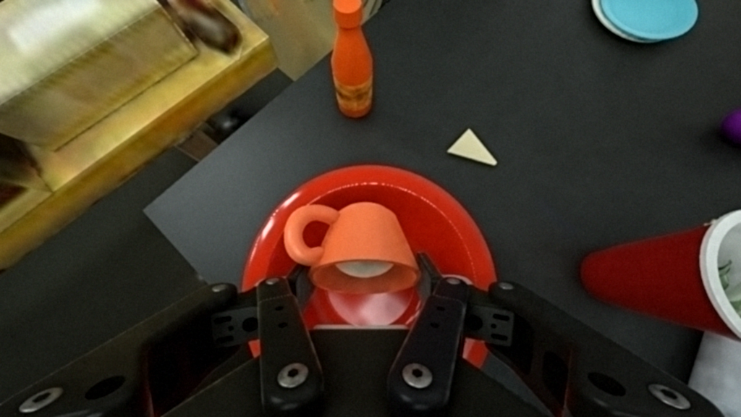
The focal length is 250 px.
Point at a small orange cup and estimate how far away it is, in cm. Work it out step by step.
Position in the image: (364, 239)
Endpoints: (288, 252), (408, 246)
Apparent size = sqrt((408 - 288)^2 + (252 - 246)^2) = 120 px
Physical size ≈ 6.0 cm
Depth = focal length * physical size / apparent size = 250 * 6.0 / 120 = 12.5 cm
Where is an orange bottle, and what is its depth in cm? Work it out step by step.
Position in the image: (346, 82)
Endpoints: (331, 59), (371, 57)
Apparent size = sqrt((371 - 331)^2 + (59 - 57)^2) = 40 px
Physical size ≈ 3.3 cm
Depth = focal length * physical size / apparent size = 250 * 3.3 / 40 = 20.6 cm
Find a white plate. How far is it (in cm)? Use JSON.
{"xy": [595, 6], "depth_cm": 28.4}
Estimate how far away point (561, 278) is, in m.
0.222
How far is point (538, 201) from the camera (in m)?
0.238
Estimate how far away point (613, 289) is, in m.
0.189
